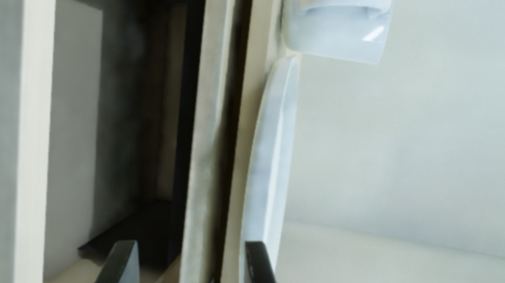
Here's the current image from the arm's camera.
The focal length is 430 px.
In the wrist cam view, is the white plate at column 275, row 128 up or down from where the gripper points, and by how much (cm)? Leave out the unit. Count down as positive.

-2.3

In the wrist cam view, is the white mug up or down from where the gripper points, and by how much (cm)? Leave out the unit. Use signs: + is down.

-12.3

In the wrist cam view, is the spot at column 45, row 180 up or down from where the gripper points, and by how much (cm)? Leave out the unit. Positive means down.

-1.9

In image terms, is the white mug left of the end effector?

no

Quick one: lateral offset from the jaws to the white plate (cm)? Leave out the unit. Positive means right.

+5.3

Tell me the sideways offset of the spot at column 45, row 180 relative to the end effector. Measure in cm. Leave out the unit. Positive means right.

-6.5

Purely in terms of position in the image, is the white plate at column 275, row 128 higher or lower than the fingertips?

higher

